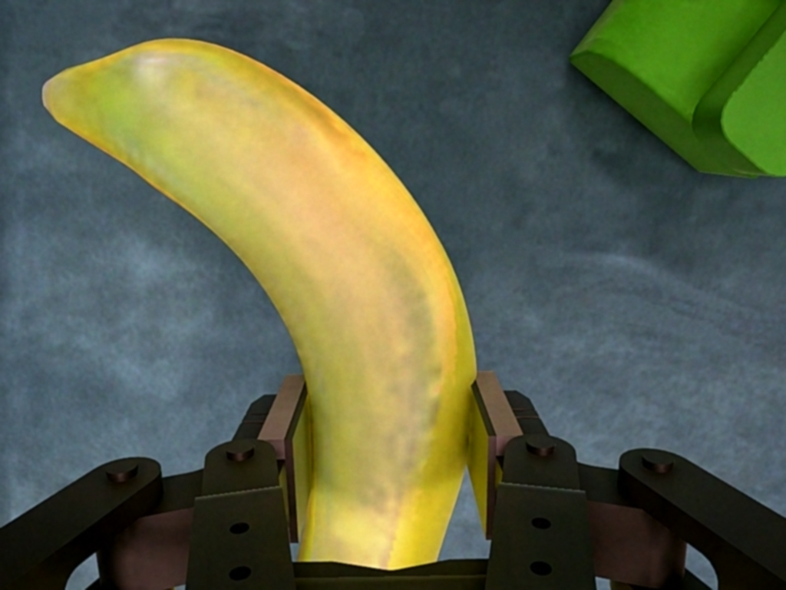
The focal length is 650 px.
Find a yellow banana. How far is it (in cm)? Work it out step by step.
Position in the image: (283, 192)
Endpoints: (167, 38), (443, 537)
Size in the image = √((443 − 167)² + (537 − 38)²) = 570 px
True size ≈ 11.7 cm
Depth = focal length × true size / size in the image = 650 × 11.7 / 570 = 13.3 cm
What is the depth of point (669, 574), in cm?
10.5
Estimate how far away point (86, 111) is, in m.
0.13
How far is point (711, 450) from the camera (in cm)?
25.7
